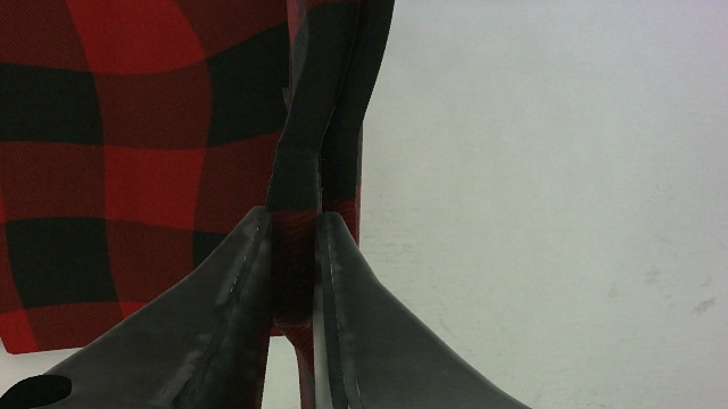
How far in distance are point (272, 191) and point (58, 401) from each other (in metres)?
0.071

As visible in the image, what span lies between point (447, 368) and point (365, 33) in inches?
3.52

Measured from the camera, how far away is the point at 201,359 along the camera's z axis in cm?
7.6

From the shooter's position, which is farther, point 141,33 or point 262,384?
point 141,33

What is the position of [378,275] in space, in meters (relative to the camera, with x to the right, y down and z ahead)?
(0.007, 0.033, 0.348)

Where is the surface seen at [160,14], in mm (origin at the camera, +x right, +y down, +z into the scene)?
(-77, -72, 282)

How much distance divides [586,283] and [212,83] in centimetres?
20.9

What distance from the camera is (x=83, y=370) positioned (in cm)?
7.3

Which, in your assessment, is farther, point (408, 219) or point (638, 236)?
point (638, 236)

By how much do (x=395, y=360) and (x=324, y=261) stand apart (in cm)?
3.5

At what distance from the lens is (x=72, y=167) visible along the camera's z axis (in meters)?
0.293

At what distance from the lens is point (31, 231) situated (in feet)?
0.969

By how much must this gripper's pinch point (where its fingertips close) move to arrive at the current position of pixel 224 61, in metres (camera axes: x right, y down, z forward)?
(-0.040, -0.054, 0.147)

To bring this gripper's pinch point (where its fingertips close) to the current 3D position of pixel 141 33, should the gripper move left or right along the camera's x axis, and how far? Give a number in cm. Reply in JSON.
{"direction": "left", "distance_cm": 7.2}

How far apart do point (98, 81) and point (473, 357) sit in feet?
0.704

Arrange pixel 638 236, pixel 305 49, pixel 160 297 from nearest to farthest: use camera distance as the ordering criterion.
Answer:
pixel 160 297
pixel 305 49
pixel 638 236

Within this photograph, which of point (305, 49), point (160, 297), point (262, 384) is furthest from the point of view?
point (305, 49)

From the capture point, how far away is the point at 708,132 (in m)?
0.371

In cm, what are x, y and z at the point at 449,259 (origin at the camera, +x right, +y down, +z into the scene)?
(4.1, 2.6, 35.4)

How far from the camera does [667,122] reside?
364 mm

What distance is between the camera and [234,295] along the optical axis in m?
0.095

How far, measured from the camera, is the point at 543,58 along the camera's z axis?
0.344m

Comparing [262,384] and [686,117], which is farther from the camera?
[686,117]

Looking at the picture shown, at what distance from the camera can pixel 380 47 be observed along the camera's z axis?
146 mm

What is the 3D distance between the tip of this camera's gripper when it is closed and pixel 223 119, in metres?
0.160

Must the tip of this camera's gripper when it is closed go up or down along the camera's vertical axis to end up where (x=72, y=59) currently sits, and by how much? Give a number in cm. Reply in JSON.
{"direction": "up", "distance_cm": 5.5}

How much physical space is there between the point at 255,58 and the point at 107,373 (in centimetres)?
22.2
